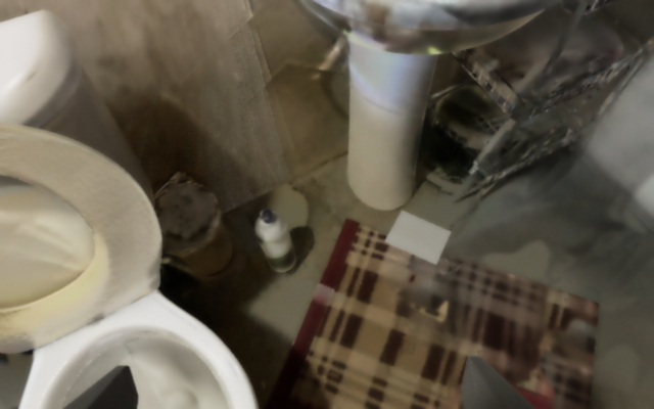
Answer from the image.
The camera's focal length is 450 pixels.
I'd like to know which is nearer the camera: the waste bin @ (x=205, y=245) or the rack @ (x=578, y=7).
Of the waste bin @ (x=205, y=245) and the rack @ (x=578, y=7), the camera is closer to the rack.
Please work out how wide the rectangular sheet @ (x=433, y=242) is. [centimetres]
The width across the rectangular sheet @ (x=433, y=242) works out to 14.8 cm.
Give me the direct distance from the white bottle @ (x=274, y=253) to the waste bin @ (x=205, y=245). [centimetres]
A straight line from the white bottle @ (x=274, y=253) to the waste bin @ (x=205, y=245) would be 16.1 cm long.
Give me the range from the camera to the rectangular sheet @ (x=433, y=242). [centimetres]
The range from the camera to the rectangular sheet @ (x=433, y=242) is 123.7 cm.
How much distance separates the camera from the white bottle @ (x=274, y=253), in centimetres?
The camera is separated from the white bottle @ (x=274, y=253) by 108.5 cm.
